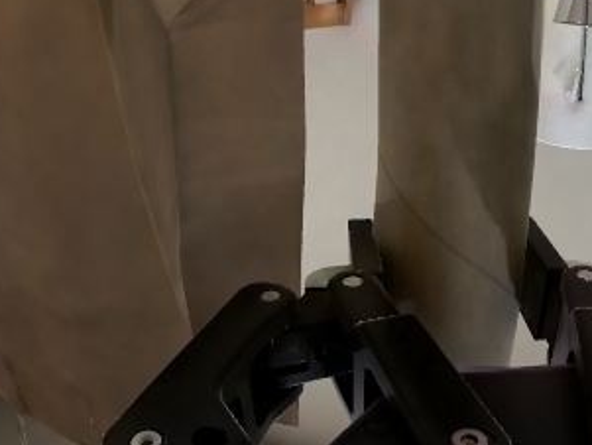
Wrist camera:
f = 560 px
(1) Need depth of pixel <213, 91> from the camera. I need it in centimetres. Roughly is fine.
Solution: 30 centimetres
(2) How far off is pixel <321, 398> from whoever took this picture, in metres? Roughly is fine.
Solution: 1.89 metres
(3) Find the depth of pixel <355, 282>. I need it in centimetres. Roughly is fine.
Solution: 12 centimetres
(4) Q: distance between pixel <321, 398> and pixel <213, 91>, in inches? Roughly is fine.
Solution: 68 inches
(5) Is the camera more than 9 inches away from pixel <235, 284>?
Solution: yes
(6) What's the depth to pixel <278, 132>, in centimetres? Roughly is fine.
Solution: 33 centimetres
